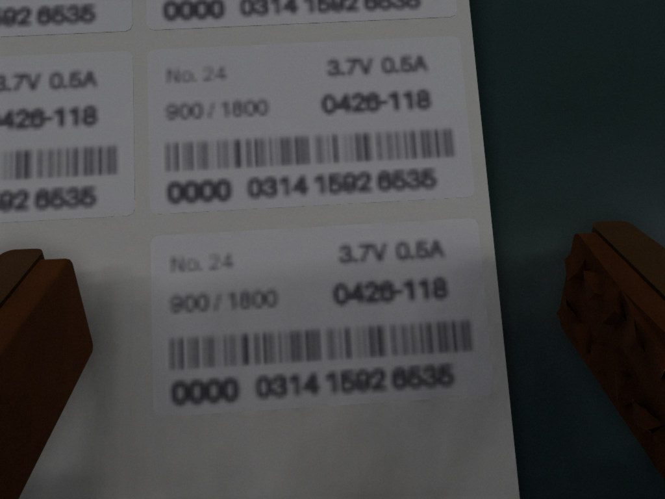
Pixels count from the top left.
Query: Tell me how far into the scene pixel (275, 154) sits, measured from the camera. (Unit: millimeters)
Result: 85 mm
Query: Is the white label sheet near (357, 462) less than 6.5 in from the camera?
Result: Yes
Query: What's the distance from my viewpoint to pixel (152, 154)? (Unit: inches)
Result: 3 in
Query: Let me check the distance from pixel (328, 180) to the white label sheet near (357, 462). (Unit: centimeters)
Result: 4 cm
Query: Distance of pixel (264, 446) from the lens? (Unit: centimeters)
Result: 8 cm
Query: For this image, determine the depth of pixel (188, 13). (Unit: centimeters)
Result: 9 cm
